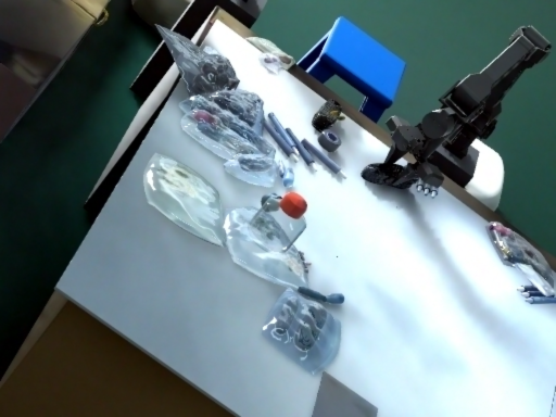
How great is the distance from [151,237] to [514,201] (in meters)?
2.06

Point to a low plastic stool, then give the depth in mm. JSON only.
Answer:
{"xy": [352, 52], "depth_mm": 5223}

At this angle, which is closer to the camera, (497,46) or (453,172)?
(453,172)

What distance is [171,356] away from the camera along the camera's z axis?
3553 mm

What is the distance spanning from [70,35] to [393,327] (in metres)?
1.00

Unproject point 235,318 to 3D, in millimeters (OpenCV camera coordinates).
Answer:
(-78, 201, 3756)

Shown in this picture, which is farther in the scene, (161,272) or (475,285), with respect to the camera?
(475,285)

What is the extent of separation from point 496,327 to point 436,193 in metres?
0.39

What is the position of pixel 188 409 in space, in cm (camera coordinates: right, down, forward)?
(-15.7, 35.3, 361.1)

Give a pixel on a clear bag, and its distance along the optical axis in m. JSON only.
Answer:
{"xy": [272, 268], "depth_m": 3.930}

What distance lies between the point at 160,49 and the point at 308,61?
711 mm

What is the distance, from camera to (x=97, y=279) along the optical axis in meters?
3.59

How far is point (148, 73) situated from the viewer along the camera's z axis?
15.804 ft

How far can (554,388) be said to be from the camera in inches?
168.25

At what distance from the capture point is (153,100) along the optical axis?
14.802 ft

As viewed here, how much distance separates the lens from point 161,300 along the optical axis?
144.03 inches

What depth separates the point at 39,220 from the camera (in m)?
4.24

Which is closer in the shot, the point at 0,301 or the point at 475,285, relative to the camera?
the point at 0,301

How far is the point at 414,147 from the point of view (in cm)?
437.4
